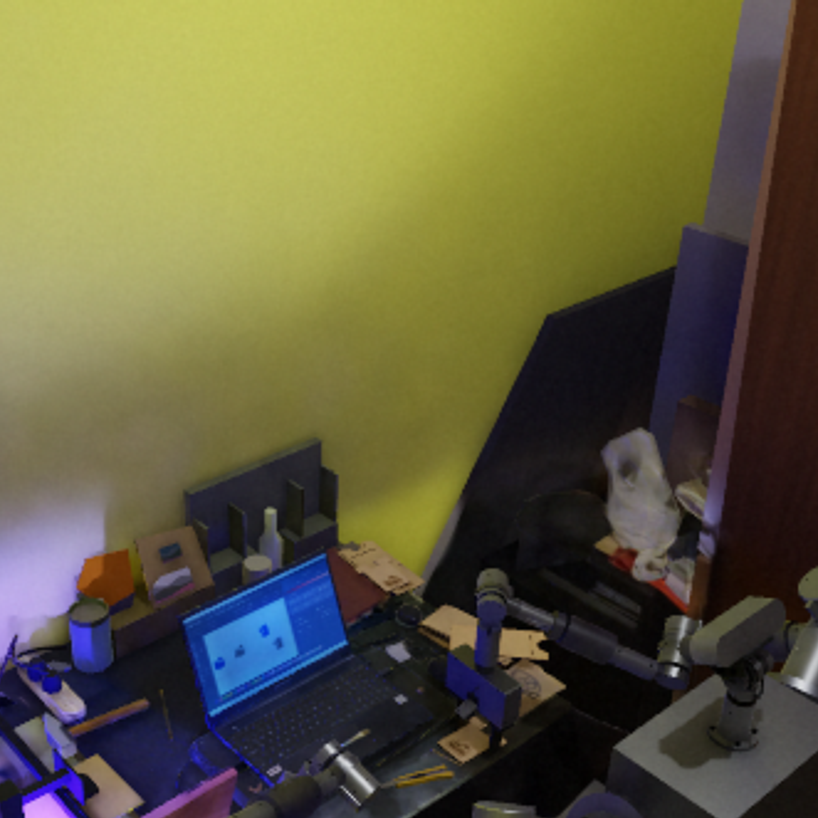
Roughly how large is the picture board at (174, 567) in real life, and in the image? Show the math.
Actual size ≈ 14.2 cm
Edges: (165, 531), (183, 597)
Apparent size = √((183 − 165)² + (597 − 531)²) = 68 px
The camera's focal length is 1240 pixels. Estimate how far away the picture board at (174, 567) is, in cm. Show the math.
Depth = focal length × actual size ÷ apparent size = 1240 × 14.2 ÷ 68 = 258.9 cm
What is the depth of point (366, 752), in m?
2.273
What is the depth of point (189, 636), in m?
2.296
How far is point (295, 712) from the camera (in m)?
2.365
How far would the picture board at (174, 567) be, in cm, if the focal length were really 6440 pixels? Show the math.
Depth = focal length × actual size ÷ apparent size = 6440 × 14.2 ÷ 68 = 1344.8 cm
